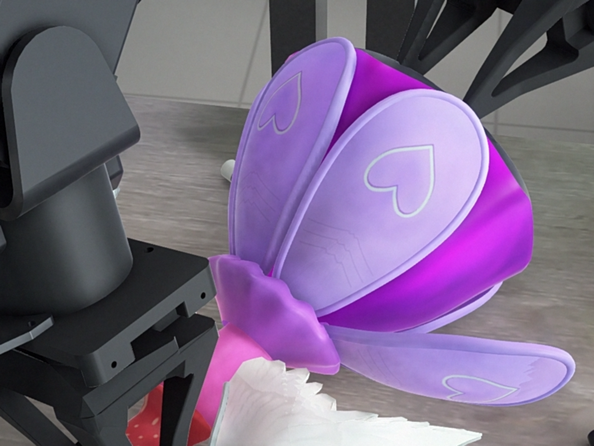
In camera coordinates, the purple fairy toy at pixel (319, 274) has a depth of 19.7 inches.
The distance from the camera to the point at (7, 342) is 16.3 inches.
The segment joining the purple fairy toy at pixel (319, 274) and the point at (181, 433) has a length of 3.3 inches.
Between the point at (168, 333) and the point at (7, 342), the distance is 2.7 inches.
The 3D distance between the point at (406, 220) and the point at (302, 151) comes to 2.0 inches.
Seen from the camera, the point at (181, 433) lies at a depth of 18.8 inches.
Measured from the camera, the point at (152, 379) is 17.2 inches away.
